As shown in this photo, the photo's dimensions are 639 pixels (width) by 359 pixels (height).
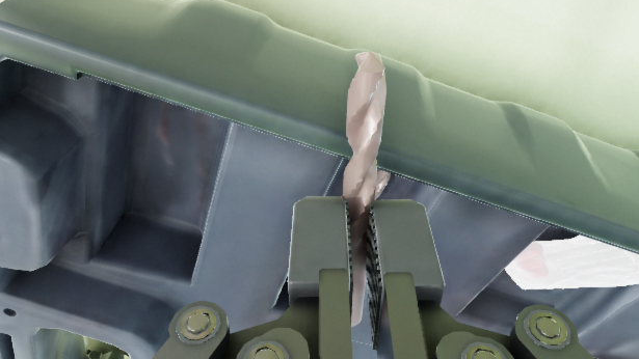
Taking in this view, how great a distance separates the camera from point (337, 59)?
0.117 m

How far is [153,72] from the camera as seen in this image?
3.56 inches

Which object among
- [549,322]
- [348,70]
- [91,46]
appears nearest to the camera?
[549,322]

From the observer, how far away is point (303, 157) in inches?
4.84

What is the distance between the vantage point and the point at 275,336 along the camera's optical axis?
6.4 cm

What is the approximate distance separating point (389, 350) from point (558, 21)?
0.096 m

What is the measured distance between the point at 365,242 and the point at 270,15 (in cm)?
6.9

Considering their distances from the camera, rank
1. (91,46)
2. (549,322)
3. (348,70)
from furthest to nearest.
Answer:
(348,70) → (91,46) → (549,322)

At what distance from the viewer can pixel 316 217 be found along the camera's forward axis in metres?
0.079

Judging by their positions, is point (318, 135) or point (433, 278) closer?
point (433, 278)

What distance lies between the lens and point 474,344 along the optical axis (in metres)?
0.063

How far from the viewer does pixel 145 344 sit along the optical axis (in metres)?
0.153

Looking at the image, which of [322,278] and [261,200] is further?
[261,200]

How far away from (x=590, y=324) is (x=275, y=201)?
0.106m

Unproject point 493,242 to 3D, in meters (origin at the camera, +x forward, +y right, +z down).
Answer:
(0.138, 0.046, 0.017)

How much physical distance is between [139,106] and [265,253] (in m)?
0.053

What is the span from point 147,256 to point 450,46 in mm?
106

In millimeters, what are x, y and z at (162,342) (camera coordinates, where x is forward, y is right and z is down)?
(158, -48, 50)

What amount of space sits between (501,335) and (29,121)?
10.4cm

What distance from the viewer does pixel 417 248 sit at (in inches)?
2.96

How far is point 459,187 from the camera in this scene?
0.100 m

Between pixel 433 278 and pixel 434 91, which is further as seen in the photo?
pixel 434 91

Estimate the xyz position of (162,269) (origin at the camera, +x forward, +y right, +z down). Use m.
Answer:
(0.156, -0.047, 0.027)
